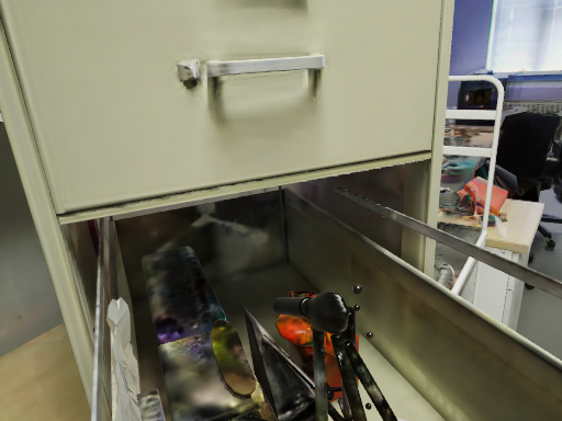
[request] Find the distance between the spot at pixel column 22, row 363 and the camera. Roughly is fine. Use a full sentence.
[reply] The distance between the lens and the spot at pixel column 22, row 363 is 82 centimeters.
[request] Seen from the camera, which is farther off, the spot at pixel column 508, row 337 or the black stand at column 326, row 307? Use a full sentence.
[reply] From the camera's viewpoint, the farther of the spot at pixel column 508, row 337 and the black stand at column 326, row 307 is the spot at pixel column 508, row 337.
[request] Which sits in front relative to the camera, the spot at pixel column 4, row 47 or the spot at pixel column 215, row 148? Use a full sentence.
[reply] Looking at the spot at pixel column 4, row 47 and the spot at pixel column 215, row 148, the camera sits closer to the spot at pixel column 4, row 47.
[request] is the spot at pixel column 41, row 402 closer than 200 centimeters to the camera
Yes or no?
[reply] yes
[request] What's the distance from my viewpoint to the spot at pixel column 284, row 311? Roughly is fine. Use a full sentence.
[reply] By my estimate, the spot at pixel column 284, row 311 is 36 centimeters from the camera.
[request] Calculate the distance from the spot at pixel column 22, row 363 to the black stand at column 326, row 307. Roughly is fine. Use a full sentence.
[reply] The vector from the spot at pixel column 22, row 363 to the black stand at column 326, row 307 has a length of 80 centimeters.
[request] What's the depth to the spot at pixel column 82, row 255? Roughly is fine. Use a full sentence.
[reply] From where the picture was taken, the spot at pixel column 82, row 255 is about 49 centimeters away.
